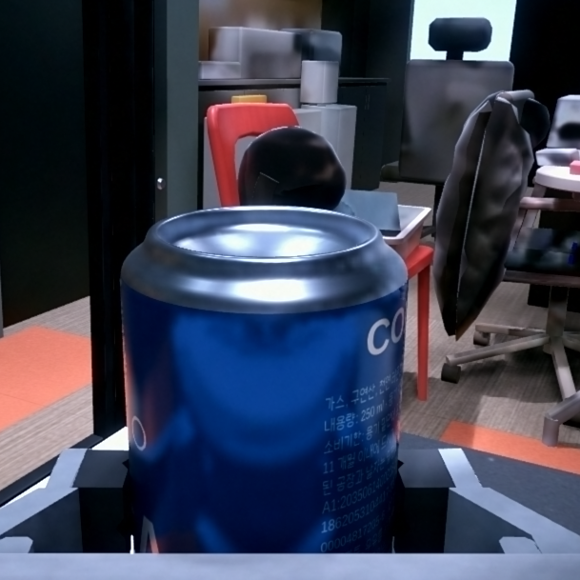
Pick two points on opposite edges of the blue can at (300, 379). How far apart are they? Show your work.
Real size ≈ 4.8 cm
Endpoints: (124, 379), (402, 379)
Size in pixels = 402 - 124 = 278 px
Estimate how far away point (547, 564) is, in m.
0.109
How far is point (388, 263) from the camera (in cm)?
13.4
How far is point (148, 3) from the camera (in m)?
0.469
